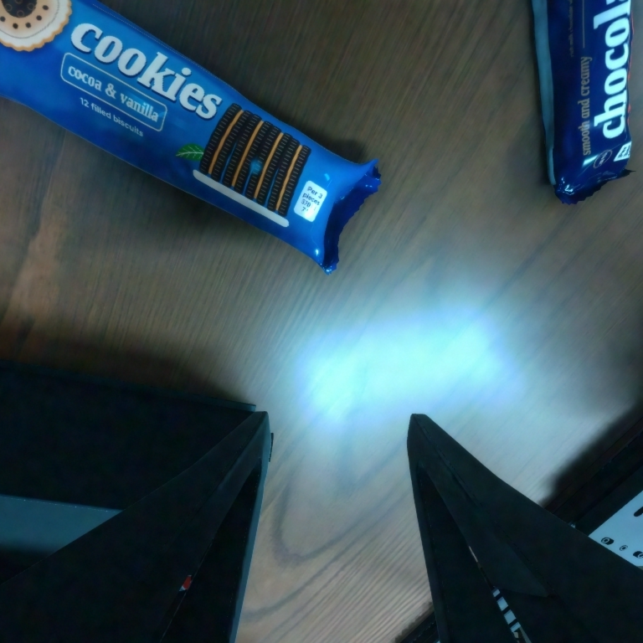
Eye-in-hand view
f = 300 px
> Report the point-to-point distance between the blue cookie pack at <285, 196> and the spot at <74, 60>. [mm]
The straight-line distance between the blue cookie pack at <285, 196> and the spot at <74, 60> is 83 mm.
> From this vantage point, how far off is the dark blue chocolate bar at <569, 51> (mm)?
The estimated depth of the dark blue chocolate bar at <569, 51> from the camera is 129 mm.
> Need to know how much deeper the spot at <269, 621> is than the spot at <634, 560>. [mm]
The extra depth of the spot at <269, 621> over the spot at <634, 560> is 67 mm.
> Which of the spot at <277, 473> and the blue cookie pack at <285, 196> is at the greater distance from the camera?
Looking at the spot at <277, 473> and the blue cookie pack at <285, 196>, the one further back is the spot at <277, 473>.
> Please tell me the depth of the spot at <369, 75> as seen from the camera. [mm]
The photo places the spot at <369, 75> at a depth of 141 mm.
> Estimate depth: the spot at <74, 60>. [mm]
The spot at <74, 60> lies at roughly 103 mm from the camera.
